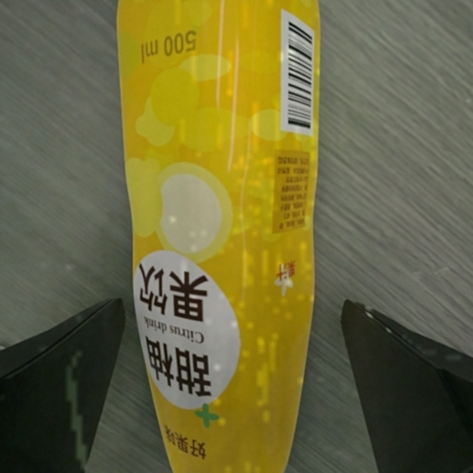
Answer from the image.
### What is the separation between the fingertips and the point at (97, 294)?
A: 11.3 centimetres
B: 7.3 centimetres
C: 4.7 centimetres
B

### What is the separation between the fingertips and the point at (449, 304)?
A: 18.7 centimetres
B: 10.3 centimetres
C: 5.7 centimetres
B

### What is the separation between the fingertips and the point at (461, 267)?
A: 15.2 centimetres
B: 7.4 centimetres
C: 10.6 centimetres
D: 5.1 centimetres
C

